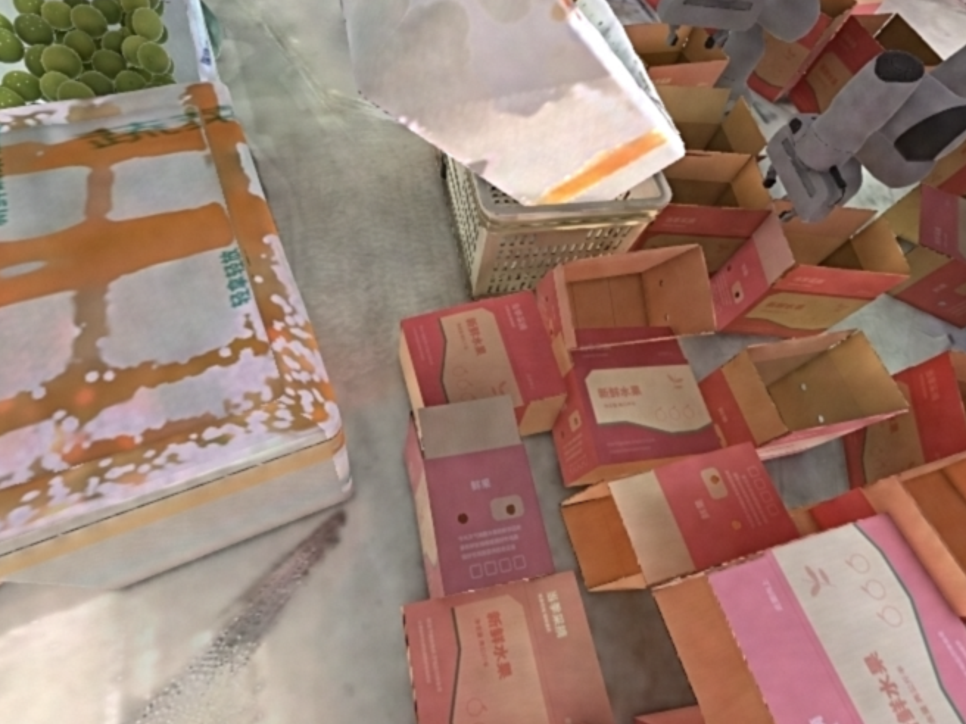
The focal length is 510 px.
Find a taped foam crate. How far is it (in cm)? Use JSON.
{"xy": [94, 246], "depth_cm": 68.0}
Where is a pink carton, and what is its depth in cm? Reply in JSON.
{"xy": [882, 721], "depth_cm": 55.0}
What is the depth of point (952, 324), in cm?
139.8
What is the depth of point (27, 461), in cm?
55.1
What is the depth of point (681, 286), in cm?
102.6
